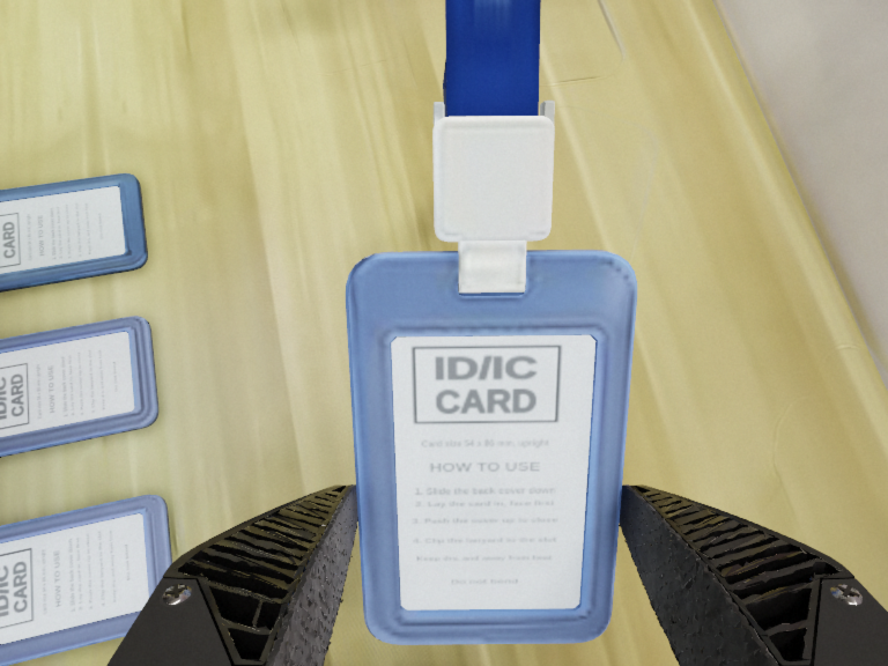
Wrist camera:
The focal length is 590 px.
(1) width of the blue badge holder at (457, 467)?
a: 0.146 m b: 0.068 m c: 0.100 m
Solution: b
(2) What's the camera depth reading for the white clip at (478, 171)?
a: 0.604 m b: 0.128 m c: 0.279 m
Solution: b
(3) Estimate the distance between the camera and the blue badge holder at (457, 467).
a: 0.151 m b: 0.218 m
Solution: a
